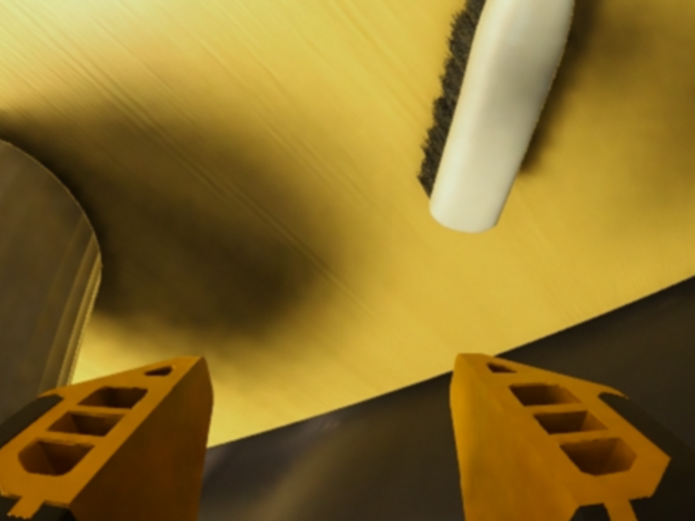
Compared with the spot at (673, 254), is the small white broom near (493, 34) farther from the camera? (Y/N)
N

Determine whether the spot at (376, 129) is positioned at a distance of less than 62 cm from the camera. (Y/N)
Y

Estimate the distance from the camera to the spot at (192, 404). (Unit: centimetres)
approximately 10.3 cm

